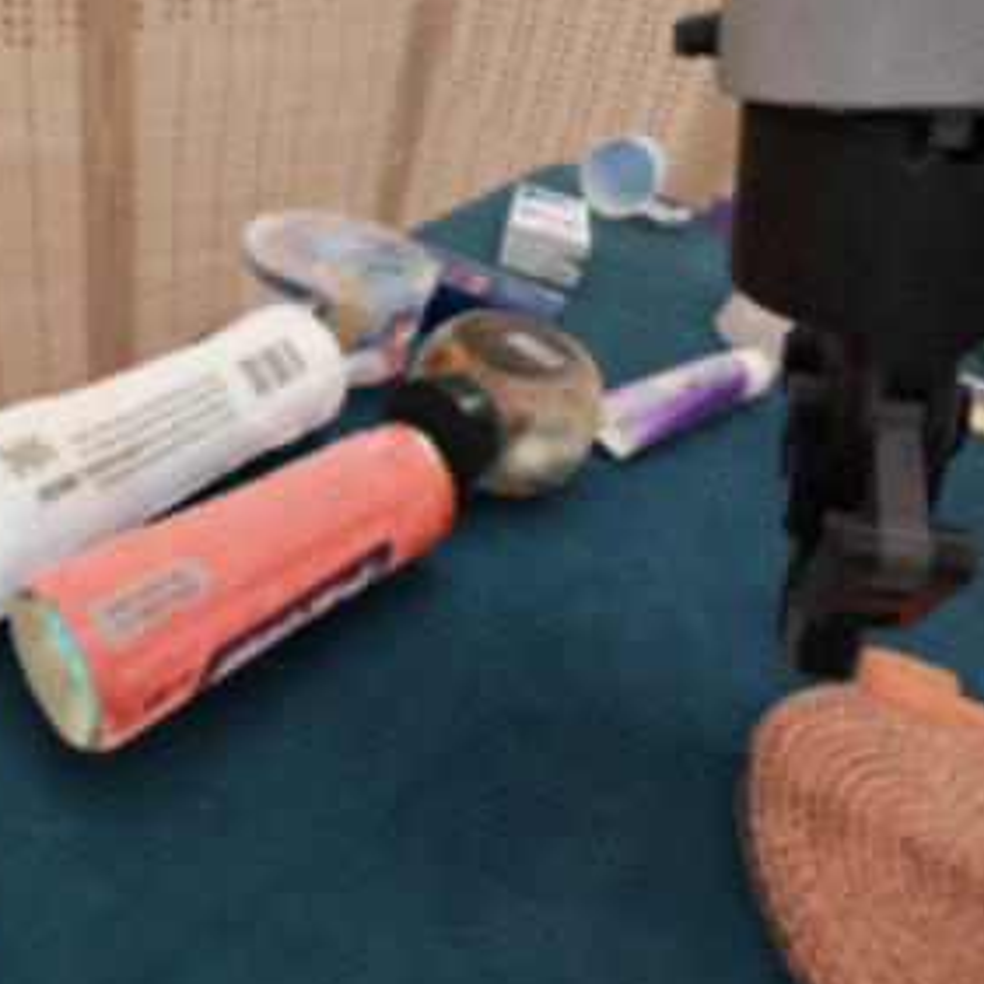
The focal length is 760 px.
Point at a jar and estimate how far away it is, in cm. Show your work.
Location: (527, 383)
Opposite edges: (465, 315), (570, 475)
Span in pixels = sqrt((570 - 465)^2 + (475 - 315)^2) = 191 px
Physical span: about 9.2 cm
Distance from the camera = focal length * physical span / span in pixels = 760 * 9.2 / 191 = 36.6 cm
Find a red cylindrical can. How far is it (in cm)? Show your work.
Location: (215, 607)
Opposite edges: (28, 682), (447, 473)
Span in pixels = sqrt((447 - 28)^2 + (682 - 473)^2) = 468 px
Physical span: about 15.3 cm
Distance from the camera = focal length * physical span / span in pixels = 760 * 15.3 / 468 = 24.8 cm
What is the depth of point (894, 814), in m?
0.270
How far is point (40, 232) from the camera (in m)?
0.937
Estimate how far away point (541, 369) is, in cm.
34.9
